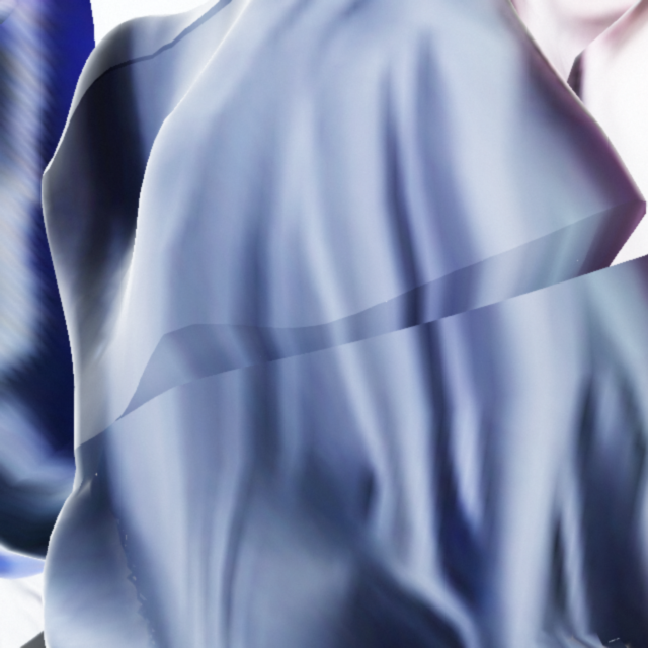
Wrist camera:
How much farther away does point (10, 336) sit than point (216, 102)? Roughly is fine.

0.05 m

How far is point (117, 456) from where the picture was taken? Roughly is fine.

0.08 m

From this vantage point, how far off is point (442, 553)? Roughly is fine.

0.08 m

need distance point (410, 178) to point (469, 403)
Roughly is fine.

0.03 m

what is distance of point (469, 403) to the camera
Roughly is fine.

0.07 m

